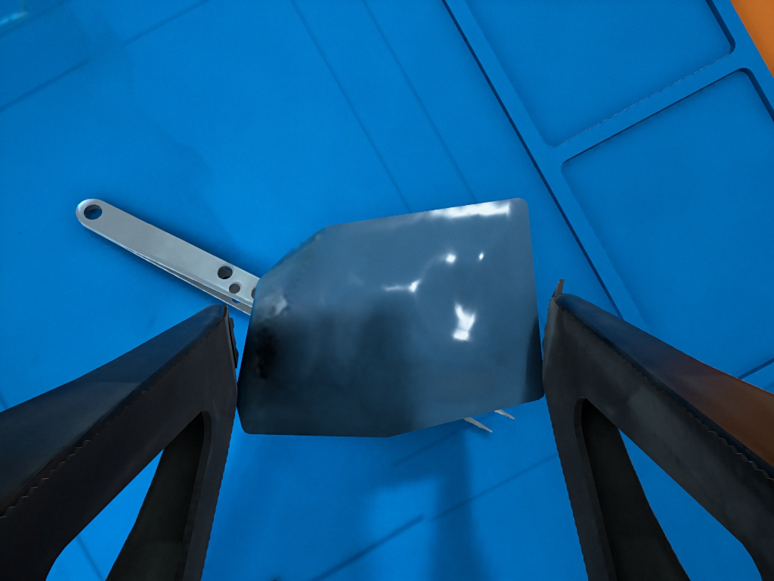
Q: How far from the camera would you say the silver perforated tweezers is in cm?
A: 16.7
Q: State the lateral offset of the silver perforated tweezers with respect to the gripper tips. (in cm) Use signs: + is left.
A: 6.9
